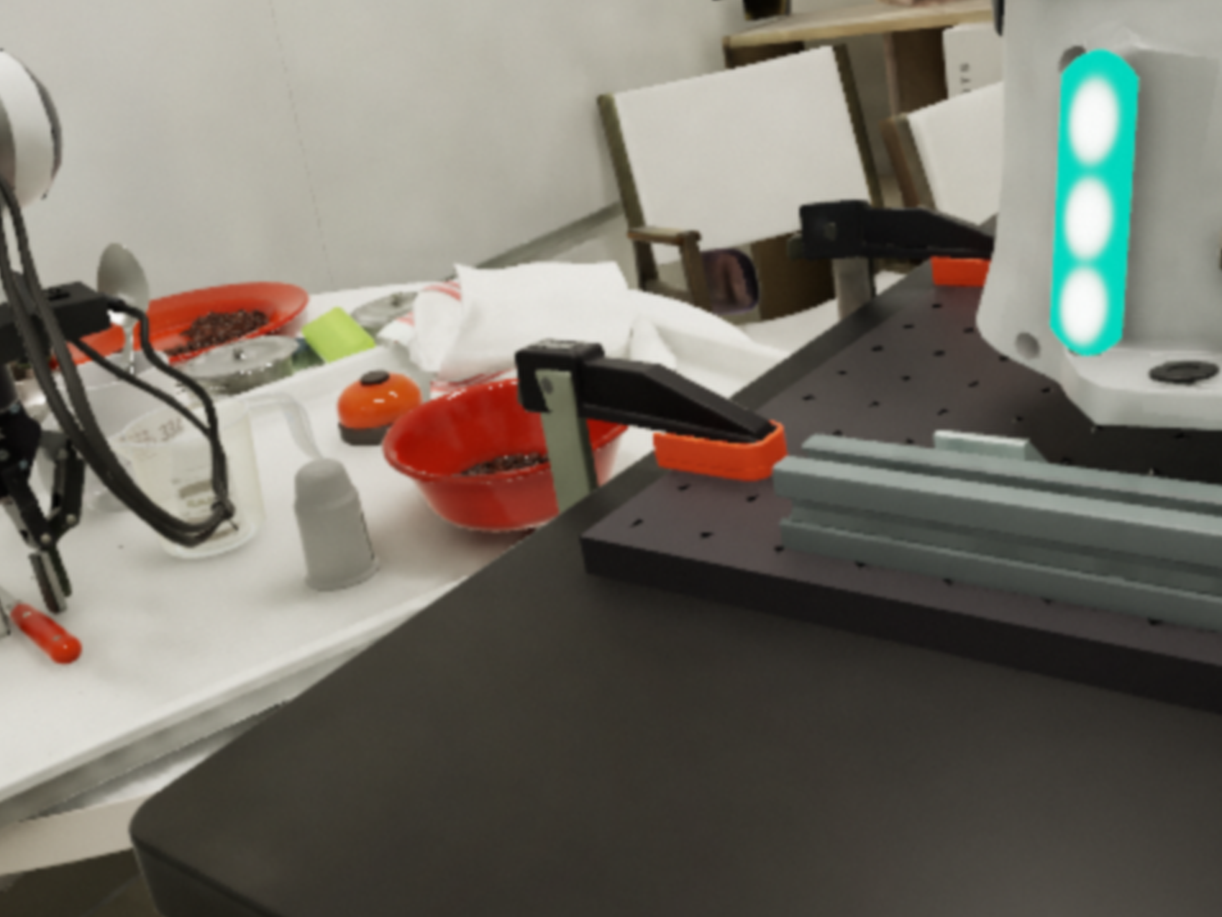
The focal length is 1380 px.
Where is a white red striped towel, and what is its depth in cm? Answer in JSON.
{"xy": [595, 303], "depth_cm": 113.4}
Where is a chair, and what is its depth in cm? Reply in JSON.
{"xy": [677, 152], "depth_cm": 236.9}
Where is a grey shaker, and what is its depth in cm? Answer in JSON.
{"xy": [344, 544], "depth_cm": 80.3}
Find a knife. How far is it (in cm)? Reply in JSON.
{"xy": [52, 646], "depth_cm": 77.6}
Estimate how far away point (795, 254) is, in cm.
62.9
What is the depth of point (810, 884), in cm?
27.8
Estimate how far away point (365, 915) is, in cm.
29.4
